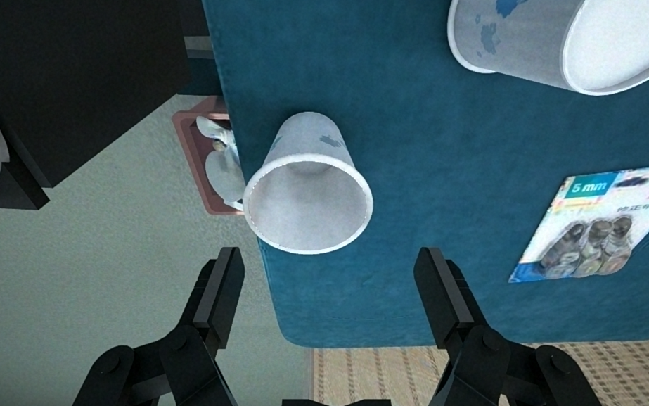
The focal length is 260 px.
camera to the white paper cup at pixel (318, 179) distance pls 221 millimetres
The point at (434, 153) vs the point at (345, 321), which is nearer the lens? the point at (434, 153)
Give me the range from the camera to the point at (576, 89). 111 millimetres
Taking the point at (282, 206) as the reference, how far behind it is the point at (290, 338) in depth? 250 millimetres
From this vantage point, how far off is the point at (266, 6)? 157 millimetres
depth of the point at (226, 49) 170 millimetres
